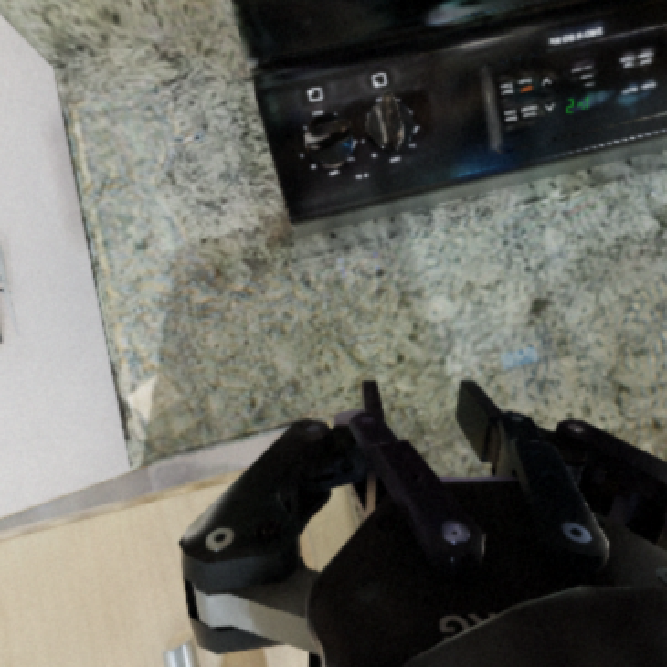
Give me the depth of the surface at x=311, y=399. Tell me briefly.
Maybe 472 mm.
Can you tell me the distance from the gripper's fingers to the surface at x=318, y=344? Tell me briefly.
321 mm from the fingertips.
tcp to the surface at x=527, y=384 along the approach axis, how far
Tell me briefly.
270 mm more.
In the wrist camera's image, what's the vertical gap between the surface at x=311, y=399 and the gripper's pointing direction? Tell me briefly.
Estimate: 129 mm down.
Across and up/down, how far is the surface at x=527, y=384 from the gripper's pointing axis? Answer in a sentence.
Shift 203 mm to the right and 112 mm down.
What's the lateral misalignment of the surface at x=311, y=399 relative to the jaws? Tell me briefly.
85 mm to the left.
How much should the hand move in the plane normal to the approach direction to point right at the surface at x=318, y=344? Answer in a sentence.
Aligning the claw with the surface at x=318, y=344 in the gripper's own frame takes 74 mm to the left and 62 mm down.
